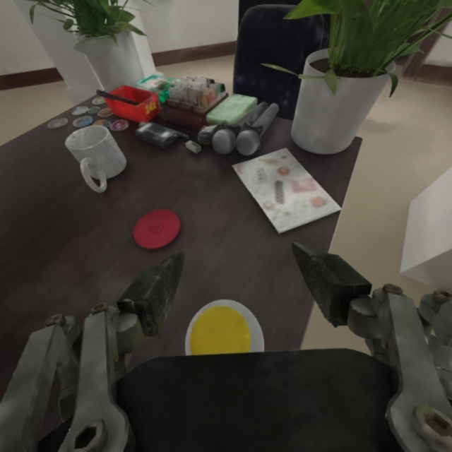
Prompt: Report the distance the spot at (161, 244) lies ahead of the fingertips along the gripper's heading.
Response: About 190mm

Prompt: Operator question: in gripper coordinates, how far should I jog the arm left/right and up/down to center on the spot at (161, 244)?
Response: 128mm left, then 78mm down

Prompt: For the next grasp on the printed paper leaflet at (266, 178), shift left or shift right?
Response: Right

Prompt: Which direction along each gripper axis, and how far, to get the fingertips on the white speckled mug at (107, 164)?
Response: 279mm left, then 59mm up, then 319mm forward

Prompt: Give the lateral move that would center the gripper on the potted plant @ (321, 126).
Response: 190mm right

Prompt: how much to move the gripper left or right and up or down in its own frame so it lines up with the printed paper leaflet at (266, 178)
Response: 77mm right, then 30mm up

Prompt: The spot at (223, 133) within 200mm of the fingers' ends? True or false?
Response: False

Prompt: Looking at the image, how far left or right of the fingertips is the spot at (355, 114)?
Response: 242mm right

